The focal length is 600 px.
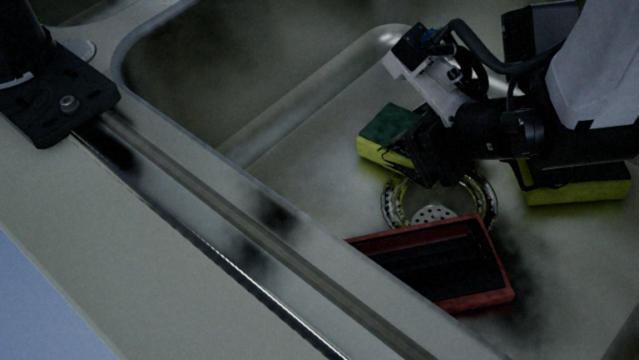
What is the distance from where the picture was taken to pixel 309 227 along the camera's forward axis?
35.6cm

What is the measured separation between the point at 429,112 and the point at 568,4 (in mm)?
160

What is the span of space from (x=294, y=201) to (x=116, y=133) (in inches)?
10.00

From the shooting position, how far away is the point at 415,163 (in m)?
0.576

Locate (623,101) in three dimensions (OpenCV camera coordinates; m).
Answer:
(0.192, -0.050, 0.376)

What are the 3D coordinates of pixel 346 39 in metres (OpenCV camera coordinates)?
(0.033, -0.171, 0.727)

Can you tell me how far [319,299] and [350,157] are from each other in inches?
14.28

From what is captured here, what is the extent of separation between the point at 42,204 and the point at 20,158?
0.050 meters

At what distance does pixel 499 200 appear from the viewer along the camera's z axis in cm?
60.3

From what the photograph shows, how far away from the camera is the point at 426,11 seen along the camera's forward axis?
28.32 inches

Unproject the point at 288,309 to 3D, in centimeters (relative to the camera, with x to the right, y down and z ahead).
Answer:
(-1.6, 6.6, 30.4)

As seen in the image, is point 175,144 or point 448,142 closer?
point 175,144

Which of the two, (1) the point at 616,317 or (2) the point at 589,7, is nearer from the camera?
(2) the point at 589,7

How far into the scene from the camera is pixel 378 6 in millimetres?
736

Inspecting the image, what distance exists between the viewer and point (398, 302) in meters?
0.319

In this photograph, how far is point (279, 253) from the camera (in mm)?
331

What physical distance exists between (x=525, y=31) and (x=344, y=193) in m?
0.241

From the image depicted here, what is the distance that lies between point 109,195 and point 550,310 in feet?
1.239

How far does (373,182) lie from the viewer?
633mm

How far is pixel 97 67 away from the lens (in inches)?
18.79

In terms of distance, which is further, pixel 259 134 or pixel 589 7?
pixel 259 134

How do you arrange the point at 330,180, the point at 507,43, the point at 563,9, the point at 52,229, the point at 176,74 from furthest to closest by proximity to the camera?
the point at 330,180 → the point at 176,74 → the point at 507,43 → the point at 563,9 → the point at 52,229

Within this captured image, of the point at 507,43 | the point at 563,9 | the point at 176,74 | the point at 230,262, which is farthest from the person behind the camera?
the point at 176,74
